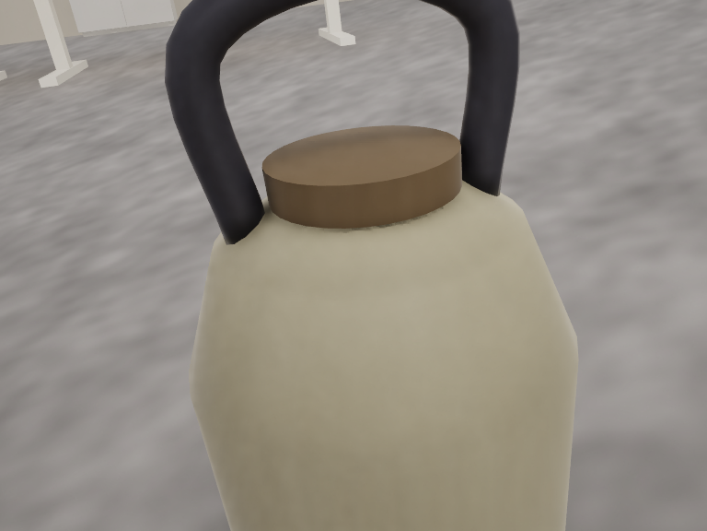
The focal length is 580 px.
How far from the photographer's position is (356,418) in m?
0.176

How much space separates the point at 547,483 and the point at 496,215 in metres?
0.098

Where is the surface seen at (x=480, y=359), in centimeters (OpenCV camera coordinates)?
(3.9, 2.9, 18.0)

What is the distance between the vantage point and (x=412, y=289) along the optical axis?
0.574ft

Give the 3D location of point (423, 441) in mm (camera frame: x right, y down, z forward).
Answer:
(21, 53, 177)

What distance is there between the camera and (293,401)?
181mm

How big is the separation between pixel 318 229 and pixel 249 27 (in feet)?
0.220

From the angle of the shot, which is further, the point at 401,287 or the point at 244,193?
the point at 244,193

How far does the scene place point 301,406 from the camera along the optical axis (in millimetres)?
180

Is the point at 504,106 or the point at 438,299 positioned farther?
the point at 504,106

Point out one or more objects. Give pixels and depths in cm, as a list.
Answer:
- brown jug lid [323, 194]: 18.4 cm

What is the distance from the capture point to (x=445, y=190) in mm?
194

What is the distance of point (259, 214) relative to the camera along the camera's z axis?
210 millimetres

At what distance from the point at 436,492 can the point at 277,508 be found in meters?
0.055

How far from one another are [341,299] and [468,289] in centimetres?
3.9

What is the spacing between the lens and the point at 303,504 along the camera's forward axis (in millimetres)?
190

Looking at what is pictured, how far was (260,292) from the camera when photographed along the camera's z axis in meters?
0.185
